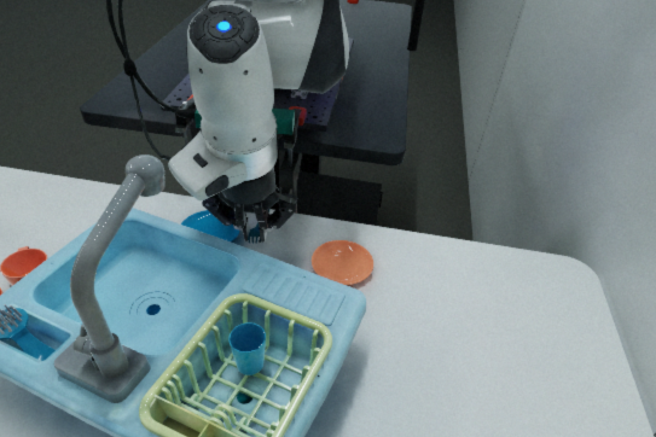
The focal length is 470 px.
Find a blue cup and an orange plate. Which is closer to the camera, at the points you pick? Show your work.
Blue cup: at (251, 343), depth ~ 55.7 cm
Orange plate: at (347, 254), depth ~ 77.0 cm
Depths: 55.7 < 77.0
Answer: blue cup
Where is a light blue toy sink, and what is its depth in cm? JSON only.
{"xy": [97, 309], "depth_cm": 40.4}
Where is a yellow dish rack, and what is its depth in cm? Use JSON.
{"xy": [214, 432], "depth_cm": 45.8}
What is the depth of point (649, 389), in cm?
60.8
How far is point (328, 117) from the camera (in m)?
0.855
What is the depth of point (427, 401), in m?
0.590
